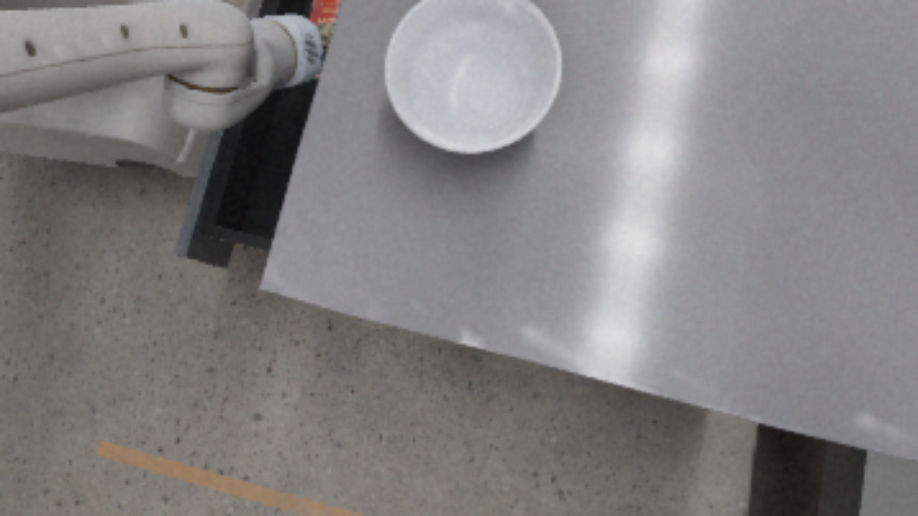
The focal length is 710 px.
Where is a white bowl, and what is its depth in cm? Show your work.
Pixel: (470, 70)
Endpoints: (411, 130), (535, 6)
Apparent size = √((535 - 411)² + (130 - 6)²) = 175 px
Actual size ≈ 12.9 cm
Distance from the camera = focal length · actual size / apparent size = 710 · 12.9 / 175 = 52.3 cm
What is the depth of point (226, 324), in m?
1.491
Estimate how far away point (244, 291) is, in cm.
149.8
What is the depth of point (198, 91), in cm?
68.3
